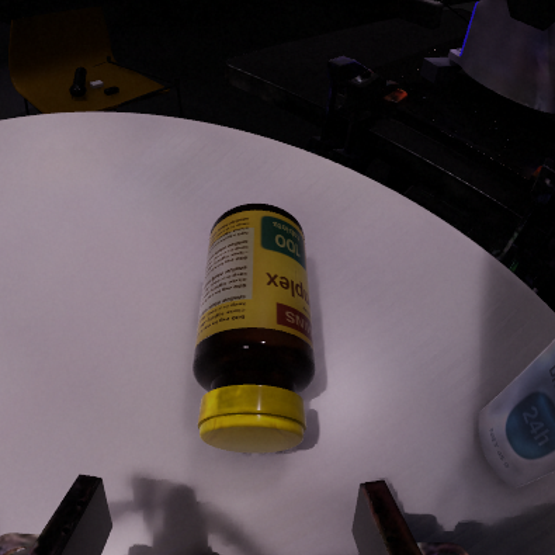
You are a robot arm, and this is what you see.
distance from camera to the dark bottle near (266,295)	0.16 meters
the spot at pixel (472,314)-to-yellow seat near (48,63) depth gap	0.87 meters
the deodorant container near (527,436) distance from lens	0.13 meters
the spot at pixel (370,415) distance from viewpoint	0.18 meters
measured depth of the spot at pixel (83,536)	0.08 meters
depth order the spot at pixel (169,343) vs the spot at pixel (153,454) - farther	the spot at pixel (169,343)
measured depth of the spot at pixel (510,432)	0.14 meters
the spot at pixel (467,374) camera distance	0.19 meters
